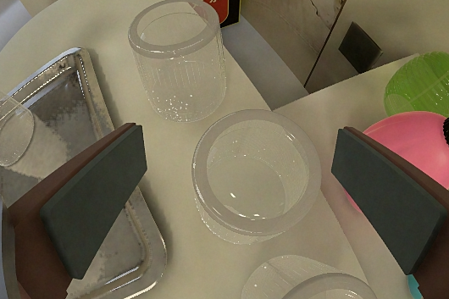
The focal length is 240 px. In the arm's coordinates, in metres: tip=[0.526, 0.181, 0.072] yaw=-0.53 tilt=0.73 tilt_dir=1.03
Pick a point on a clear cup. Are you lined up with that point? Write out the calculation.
Clear cup: pixel (241, 165)
Going straight down, the gripper lands at: (237, 154)
Gap right in the image ≈ 0.001 m
Gap up in the image ≈ -0.006 m
Image right, in the arm's axes = (cos(yaw), sin(yaw)) = (cos(-0.53), sin(-0.53)) = (0.863, -0.506)
Image up, in the arm's axes = (-sin(yaw), cos(yaw)) = (0.506, 0.863)
Move = gap right × image right + gap up × image up = 0.001 × (0.863, -0.506) + (-0.006) × (0.506, 0.863) = (-0.002, -0.006) m
New position = tip + move = (0.526, 0.181) + (-0.002, -0.006) = (0.524, 0.175) m
Length of the move = √((-0.002)² + (-0.006)²) = 0.006 m
Lined up (within 0.02 m)? 0.006 < 0.02, so yes
